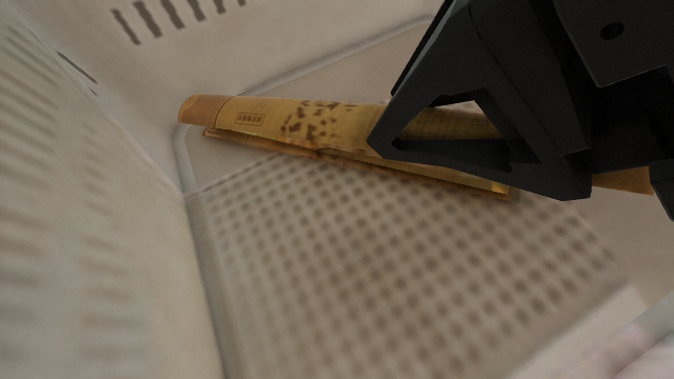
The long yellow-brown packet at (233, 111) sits 195 millimetres from the camera.
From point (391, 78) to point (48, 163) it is 259 millimetres.
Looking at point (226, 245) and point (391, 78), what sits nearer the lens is point (226, 245).
